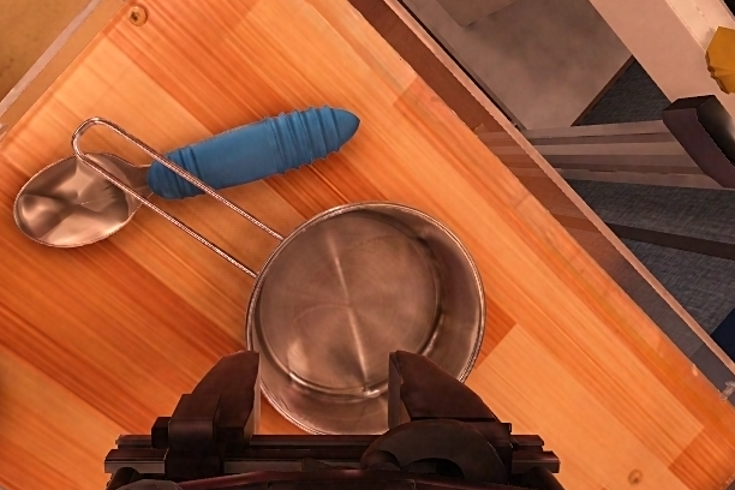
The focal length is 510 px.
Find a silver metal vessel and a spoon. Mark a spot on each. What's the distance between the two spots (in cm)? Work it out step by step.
Silver metal vessel: at (424, 298), depth ~ 23.8 cm
Spoon: at (290, 145), depth ~ 20.3 cm
Offset in the image plane ~ 9.0 cm
Depth offset = 23.8 - 20.3 = 3.5 cm
Straight-line distance = sqrt(offset in the image plane**2 + depth offset**2) = sqrt(9.0**2 + 3.5**2) = 9.7 cm
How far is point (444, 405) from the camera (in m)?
0.12
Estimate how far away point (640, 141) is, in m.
0.45
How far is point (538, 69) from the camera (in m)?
0.59
